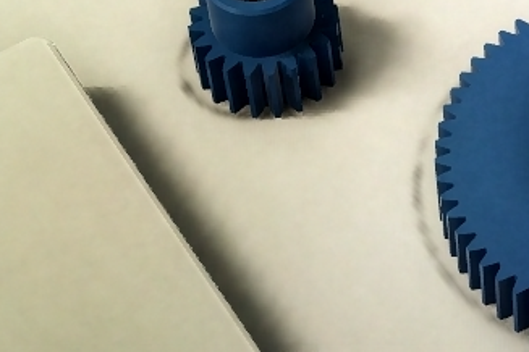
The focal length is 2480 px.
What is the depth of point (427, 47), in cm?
38.1
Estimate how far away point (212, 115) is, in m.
0.37
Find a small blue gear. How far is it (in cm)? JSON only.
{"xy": [279, 28], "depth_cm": 36.3}
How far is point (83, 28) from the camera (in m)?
0.39
